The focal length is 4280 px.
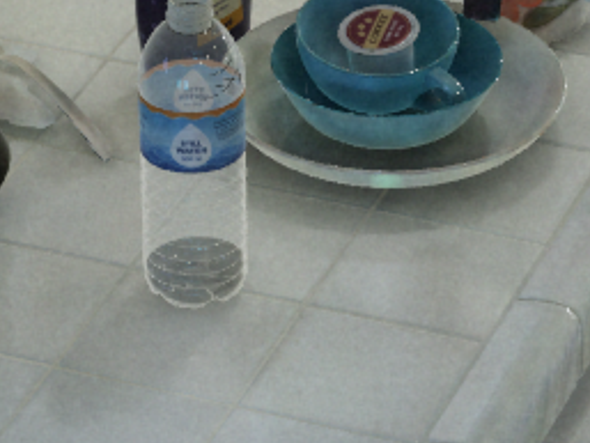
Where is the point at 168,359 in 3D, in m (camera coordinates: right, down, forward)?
(-0.073, 0.079, 2.466)

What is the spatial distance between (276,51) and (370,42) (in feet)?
0.200

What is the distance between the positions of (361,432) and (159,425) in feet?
0.373

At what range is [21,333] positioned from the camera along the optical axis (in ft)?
8.167

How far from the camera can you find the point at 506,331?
2.487 meters

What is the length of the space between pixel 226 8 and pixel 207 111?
0.286 meters

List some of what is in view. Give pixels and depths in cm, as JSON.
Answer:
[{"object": "clear water bottle", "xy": [196, 205], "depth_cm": 246.5}]

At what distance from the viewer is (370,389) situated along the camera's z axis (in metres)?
2.439

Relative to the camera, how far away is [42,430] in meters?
2.406

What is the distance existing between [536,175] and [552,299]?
0.465 ft

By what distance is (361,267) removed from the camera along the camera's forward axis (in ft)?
8.358

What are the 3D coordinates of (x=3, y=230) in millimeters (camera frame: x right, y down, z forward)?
(-176, 6, 2585)

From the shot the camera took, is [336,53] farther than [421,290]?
Yes

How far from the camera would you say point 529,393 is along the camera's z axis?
244.1cm

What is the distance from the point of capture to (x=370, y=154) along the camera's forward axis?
2.643 metres

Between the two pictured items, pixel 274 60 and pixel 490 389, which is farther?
pixel 274 60

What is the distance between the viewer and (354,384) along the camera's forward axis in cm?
244.3
